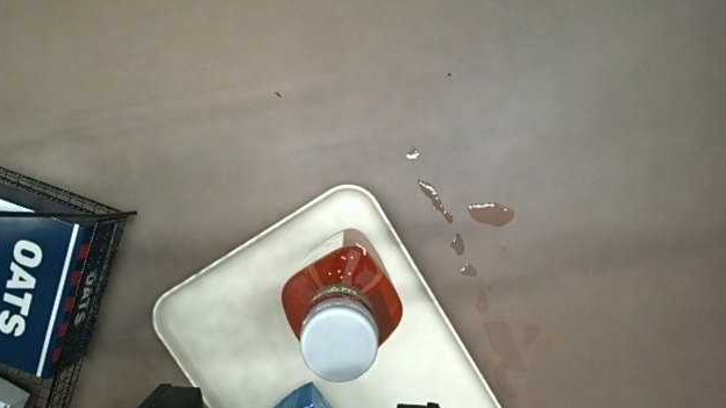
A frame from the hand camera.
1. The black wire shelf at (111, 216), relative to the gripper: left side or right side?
Looks like left.
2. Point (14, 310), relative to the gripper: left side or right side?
Looks like left.
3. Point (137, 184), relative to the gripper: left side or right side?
Looks like left.
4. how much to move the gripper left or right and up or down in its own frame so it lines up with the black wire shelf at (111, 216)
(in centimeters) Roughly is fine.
Go 20 centimeters left and 6 centimeters up.
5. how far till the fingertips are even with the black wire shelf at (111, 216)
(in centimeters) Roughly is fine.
25 centimeters from the fingertips.
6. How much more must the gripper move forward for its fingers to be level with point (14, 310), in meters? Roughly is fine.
That'd be 0.24 meters.
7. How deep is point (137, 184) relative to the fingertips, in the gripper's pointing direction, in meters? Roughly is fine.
Point (137, 184): 0.30 meters.
